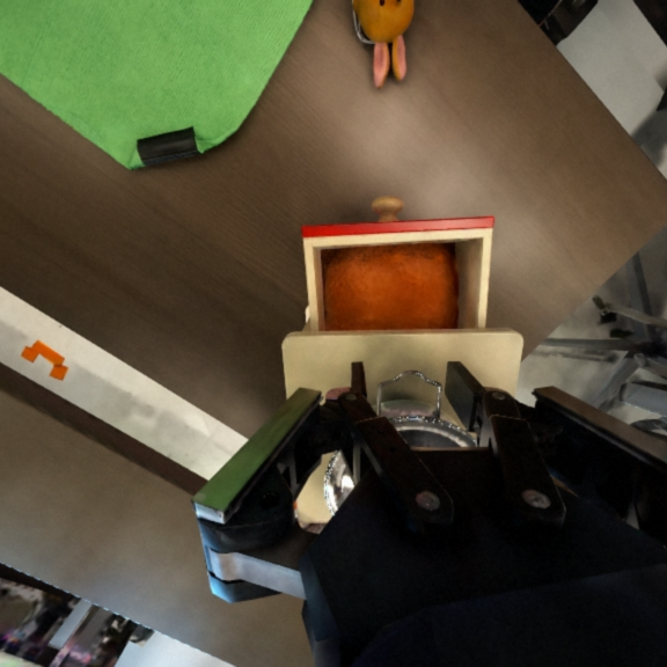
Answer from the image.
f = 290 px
<question>Looking at the image, how far left or right of the fingertips is the spot at pixel x=420, y=217 in m?</question>
<answer>right by 0.032 metres</answer>
<question>Does the end effector need a leftward or rightward shift to align with the orange plush toy at pixel x=381, y=13?</question>
<answer>left</answer>
<question>What's the move from fingertips to the spot at pixel x=467, y=272, per gripper axis in m?</question>
<answer>right by 0.049 metres / up by 0.054 metres / forward by 0.047 metres</answer>
<question>how should the end effector move to reach the spot at pixel x=105, y=72, relative to itself
Measure in m.</question>
<answer>left by 0.220 metres / up by 0.199 metres / forward by 0.119 metres</answer>
